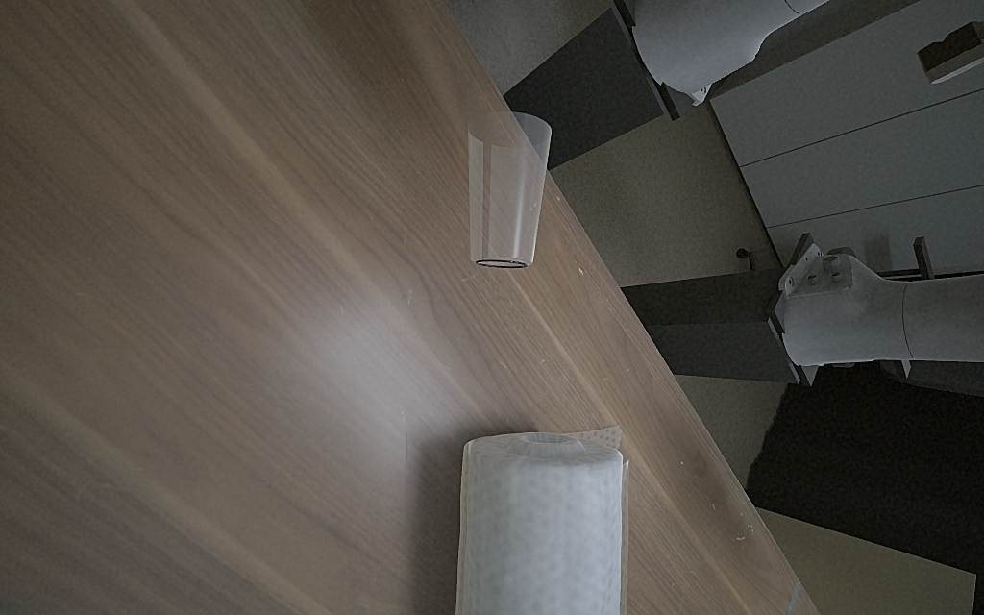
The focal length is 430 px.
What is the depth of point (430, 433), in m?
0.344
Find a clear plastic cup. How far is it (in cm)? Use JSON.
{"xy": [514, 141], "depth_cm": 32.9}
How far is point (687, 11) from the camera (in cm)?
47.2
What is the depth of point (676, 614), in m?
0.501
